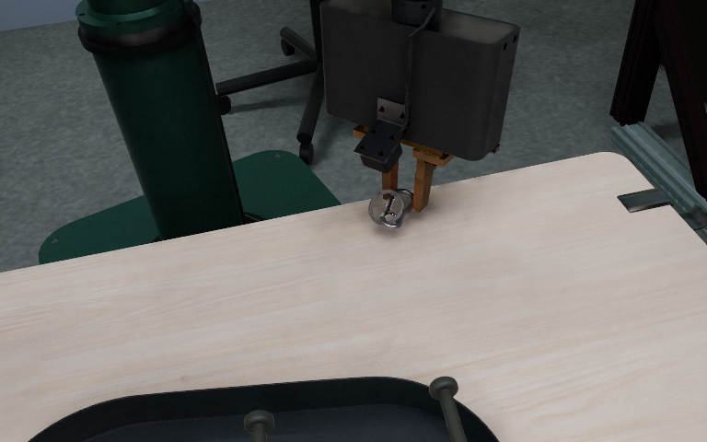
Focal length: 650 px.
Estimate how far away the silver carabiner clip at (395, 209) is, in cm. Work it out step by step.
Real span ≈ 3.7 cm
Edge pixels: (368, 209), (413, 209)
Span in the image = 413 - 368 = 45 px
Depth = focal length × real span / span in the image = 650 × 3.7 / 45 = 53.4 cm
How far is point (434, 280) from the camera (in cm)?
50.2
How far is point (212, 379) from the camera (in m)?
0.45
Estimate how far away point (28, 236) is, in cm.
153.7
